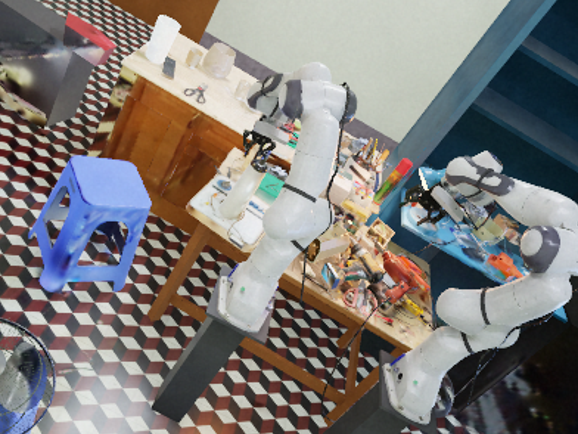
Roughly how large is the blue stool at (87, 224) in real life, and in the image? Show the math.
Actual size ≈ 49.9 cm
Endpoints: (69, 281), (110, 159)
Size in pixels = sqrt((110 - 69)^2 + (281 - 159)^2) = 129 px
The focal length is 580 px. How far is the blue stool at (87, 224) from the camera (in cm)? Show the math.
Distance = focal length * actual size / size in pixels = 580 * 49.9 / 129 = 224.4 cm
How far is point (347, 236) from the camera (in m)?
2.131
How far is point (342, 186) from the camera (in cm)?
229.7
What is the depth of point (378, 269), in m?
2.082
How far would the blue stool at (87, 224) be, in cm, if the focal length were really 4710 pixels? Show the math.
Distance = focal length * actual size / size in pixels = 4710 * 49.9 / 129 = 1821.9 cm
